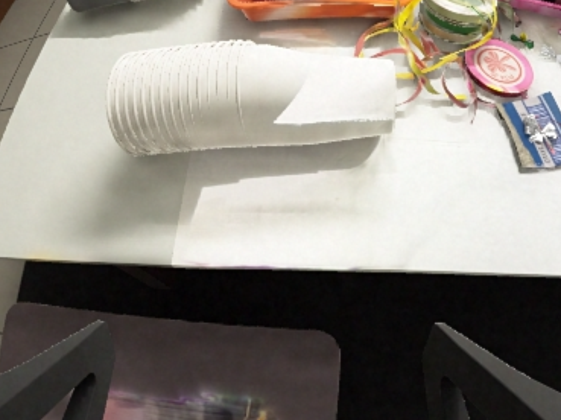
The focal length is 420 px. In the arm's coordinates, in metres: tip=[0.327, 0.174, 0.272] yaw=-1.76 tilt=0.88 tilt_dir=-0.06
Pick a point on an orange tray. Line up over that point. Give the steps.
Orange tray: at (260, 9)
Spot straight below the gripper: (316, 376)
Error right in the image ≈ -0.040 m
Error up in the image ≈ 0.316 m
Image right, in the arm's axes = (cos(yaw), sin(yaw)) = (cos(-1.76), sin(-1.76)) = (-0.188, -0.982)
Image up, in the arm's axes = (-sin(yaw), cos(yaw)) = (0.982, -0.188)
Move = error right × image right + error up × image up = -0.040 × (-0.188, -0.982) + 0.316 × (0.982, -0.188) = (0.318, -0.020) m
New position = tip + move = (0.327, 0.174) + (0.318, -0.020) = (0.645, 0.154) m
Length of the move = √(0.318² + (-0.020)²) = 0.319 m
Lined up before the move (within 0.02 m)? 0.319 ≥ 0.02, so no
